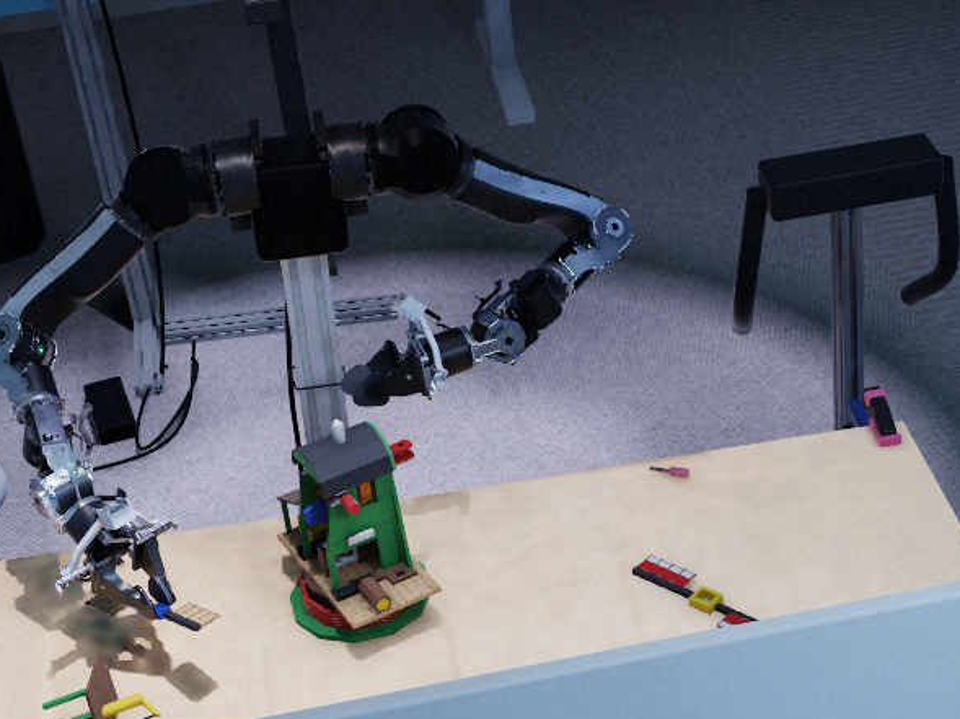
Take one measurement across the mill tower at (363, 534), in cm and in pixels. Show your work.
Actual size ≈ 9.7 cm
Opposite edges: (326, 544), (404, 525)
Size in the image = √((404 − 326)² + (544 − 525)²) = 80 px
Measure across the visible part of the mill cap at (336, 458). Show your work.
Actual size ≈ 9.7 cm
Opposite edges: (309, 472), (382, 436)
Size in the image = √((382 − 309)² + (472 − 436)²) = 81 px
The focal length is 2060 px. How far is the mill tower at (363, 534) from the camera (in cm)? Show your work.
Depth = focal length × actual size / size in the image = 2060 × 9.7 / 80 = 249.8 cm
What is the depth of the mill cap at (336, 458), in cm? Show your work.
Depth = focal length × actual size / size in the image = 2060 × 9.7 / 81 = 246.7 cm
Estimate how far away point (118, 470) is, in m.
4.082
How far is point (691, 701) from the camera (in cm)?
176.7
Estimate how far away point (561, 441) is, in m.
4.018
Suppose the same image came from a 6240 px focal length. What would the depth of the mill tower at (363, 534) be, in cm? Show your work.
Depth = focal length × actual size / size in the image = 6240 × 9.7 / 80 = 756.6 cm
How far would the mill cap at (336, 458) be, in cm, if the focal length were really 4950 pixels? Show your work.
Depth = focal length × actual size / size in the image = 4950 × 9.7 / 81 = 592.8 cm
